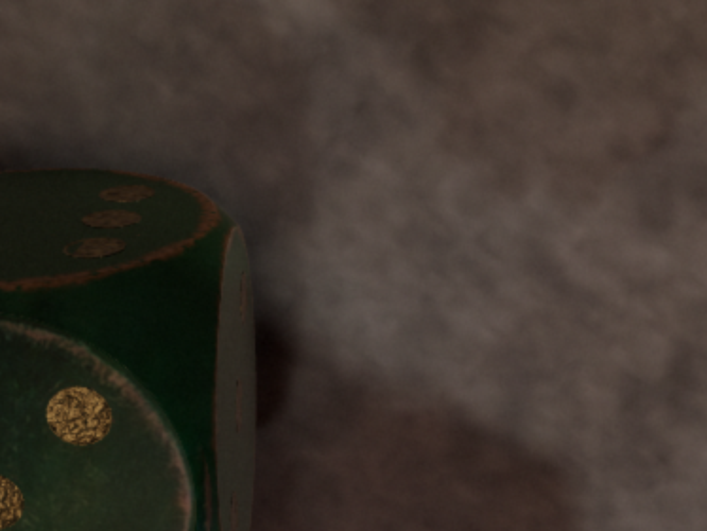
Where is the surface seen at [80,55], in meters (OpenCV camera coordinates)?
(-0.036, -0.028, 0.190)

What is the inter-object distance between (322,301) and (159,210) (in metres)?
0.04

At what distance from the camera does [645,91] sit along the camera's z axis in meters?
0.19

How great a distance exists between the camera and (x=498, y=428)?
0.21m

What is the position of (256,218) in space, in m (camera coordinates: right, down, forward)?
(-0.013, -0.007, 0.197)

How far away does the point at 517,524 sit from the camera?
0.21 metres

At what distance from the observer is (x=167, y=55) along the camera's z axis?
0.621 ft

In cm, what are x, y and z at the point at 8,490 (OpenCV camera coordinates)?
(-3.8, 2.5, 15.6)

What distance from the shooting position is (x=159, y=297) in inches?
6.11

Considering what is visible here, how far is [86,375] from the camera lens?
0.15 metres

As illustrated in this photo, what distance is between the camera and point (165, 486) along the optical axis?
15.5 centimetres

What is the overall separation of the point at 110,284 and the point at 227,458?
27 mm

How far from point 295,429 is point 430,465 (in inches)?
0.81

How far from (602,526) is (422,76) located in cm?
7.4

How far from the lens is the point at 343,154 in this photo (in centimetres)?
19.3

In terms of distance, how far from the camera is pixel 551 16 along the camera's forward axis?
0.610 feet

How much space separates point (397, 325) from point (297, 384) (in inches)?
0.67
